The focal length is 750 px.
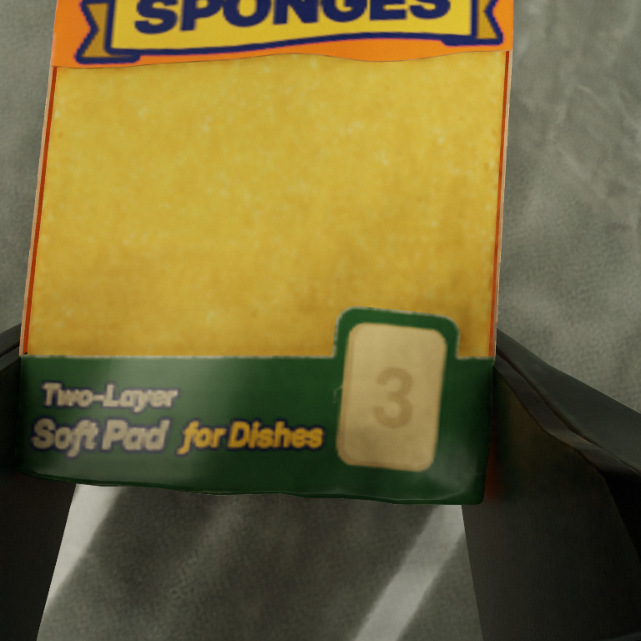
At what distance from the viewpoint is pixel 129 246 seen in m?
0.11

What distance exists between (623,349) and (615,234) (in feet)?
0.10

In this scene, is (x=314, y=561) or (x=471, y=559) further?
(x=314, y=561)

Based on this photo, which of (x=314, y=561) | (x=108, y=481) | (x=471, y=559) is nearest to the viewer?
(x=108, y=481)

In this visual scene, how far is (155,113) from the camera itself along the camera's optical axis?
112 mm

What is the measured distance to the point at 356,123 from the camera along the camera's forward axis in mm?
113

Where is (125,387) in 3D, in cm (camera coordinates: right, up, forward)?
(-2.8, -1.0, 10.9)

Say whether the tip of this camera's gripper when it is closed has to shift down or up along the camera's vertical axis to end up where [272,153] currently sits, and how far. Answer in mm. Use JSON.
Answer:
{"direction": "up", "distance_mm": 21}

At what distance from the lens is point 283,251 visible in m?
0.11

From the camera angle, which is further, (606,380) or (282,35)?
(606,380)

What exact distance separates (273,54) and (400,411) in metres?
0.06

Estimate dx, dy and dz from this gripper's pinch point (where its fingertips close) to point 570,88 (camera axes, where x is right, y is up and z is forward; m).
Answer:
(0.075, 0.057, 0.053)

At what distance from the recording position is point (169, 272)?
0.11 metres

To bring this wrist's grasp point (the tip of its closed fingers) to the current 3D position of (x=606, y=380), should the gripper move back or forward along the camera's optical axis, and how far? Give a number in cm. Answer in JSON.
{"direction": "forward", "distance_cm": 5.0}

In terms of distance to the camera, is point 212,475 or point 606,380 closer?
point 212,475

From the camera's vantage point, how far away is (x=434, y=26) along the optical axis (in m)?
0.12

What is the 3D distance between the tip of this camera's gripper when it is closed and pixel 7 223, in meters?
0.09

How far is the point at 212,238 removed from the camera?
0.363 feet

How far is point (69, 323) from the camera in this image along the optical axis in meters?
0.11

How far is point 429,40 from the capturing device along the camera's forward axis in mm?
115

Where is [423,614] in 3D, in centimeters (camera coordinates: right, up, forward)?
(2.6, -7.4, 18.8)

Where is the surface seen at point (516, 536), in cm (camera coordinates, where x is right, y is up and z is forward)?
(2.6, -2.9, 10.0)

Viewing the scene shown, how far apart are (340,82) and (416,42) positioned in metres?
0.01

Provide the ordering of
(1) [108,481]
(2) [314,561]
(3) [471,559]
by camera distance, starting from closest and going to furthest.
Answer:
(1) [108,481] < (3) [471,559] < (2) [314,561]

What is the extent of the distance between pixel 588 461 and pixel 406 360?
0.135 ft

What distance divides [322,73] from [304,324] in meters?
0.04

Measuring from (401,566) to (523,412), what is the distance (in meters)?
0.11
